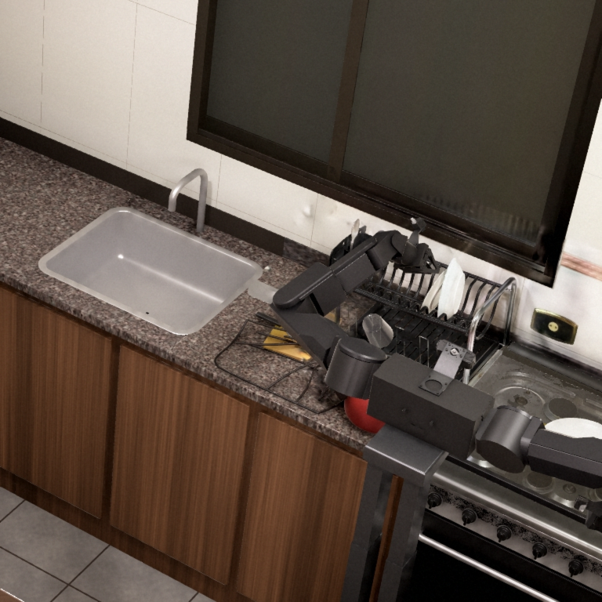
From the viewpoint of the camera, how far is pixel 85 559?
4.866 meters

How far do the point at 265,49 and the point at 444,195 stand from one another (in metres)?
0.655

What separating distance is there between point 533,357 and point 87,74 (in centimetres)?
160.4

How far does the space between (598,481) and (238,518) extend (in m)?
1.442

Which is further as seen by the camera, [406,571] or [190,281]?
[190,281]

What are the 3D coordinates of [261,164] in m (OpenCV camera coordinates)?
(-0.116, -0.399, 4.635)

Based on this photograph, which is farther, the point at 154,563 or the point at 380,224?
the point at 154,563

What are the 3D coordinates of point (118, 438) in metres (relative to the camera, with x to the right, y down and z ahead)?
(-0.533, 0.402, 4.643)

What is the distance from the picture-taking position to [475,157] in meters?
4.309

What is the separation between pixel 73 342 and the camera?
4.546 m

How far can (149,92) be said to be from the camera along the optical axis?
4.728 metres

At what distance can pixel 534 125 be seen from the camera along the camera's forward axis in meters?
4.170

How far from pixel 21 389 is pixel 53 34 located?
1078mm

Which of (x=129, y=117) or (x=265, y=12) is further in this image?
(x=129, y=117)

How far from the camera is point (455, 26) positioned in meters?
4.151

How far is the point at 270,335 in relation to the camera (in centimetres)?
440.1

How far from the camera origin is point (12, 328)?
465.5 centimetres
